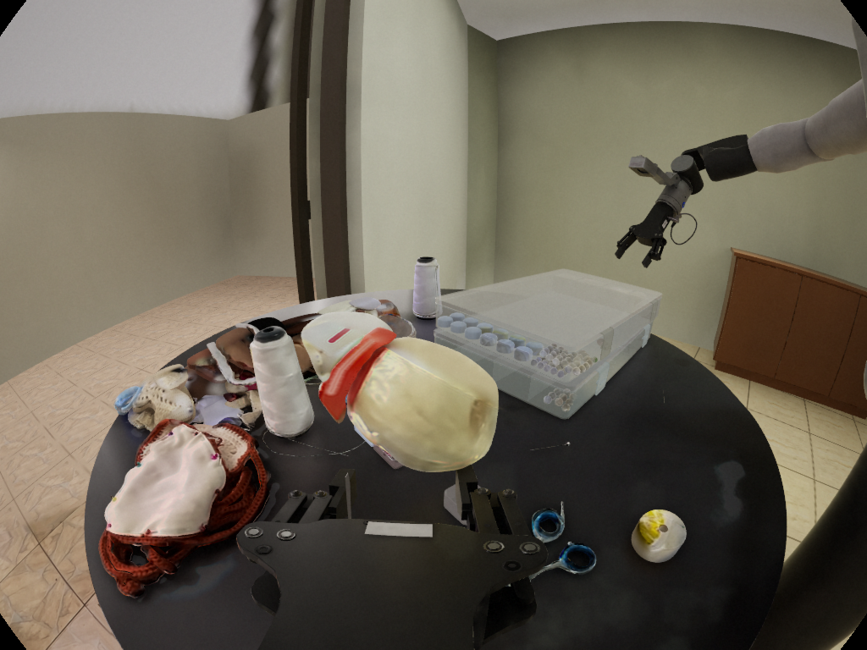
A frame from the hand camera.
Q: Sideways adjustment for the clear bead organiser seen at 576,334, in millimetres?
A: Right by 167 millimetres
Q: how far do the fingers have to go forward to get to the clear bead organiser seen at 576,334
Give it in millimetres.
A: 212 millimetres
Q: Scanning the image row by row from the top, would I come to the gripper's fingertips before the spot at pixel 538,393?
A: No
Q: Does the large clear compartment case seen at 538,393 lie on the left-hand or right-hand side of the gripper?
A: Right
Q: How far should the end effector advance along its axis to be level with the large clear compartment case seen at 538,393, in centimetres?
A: 22.6 centimetres
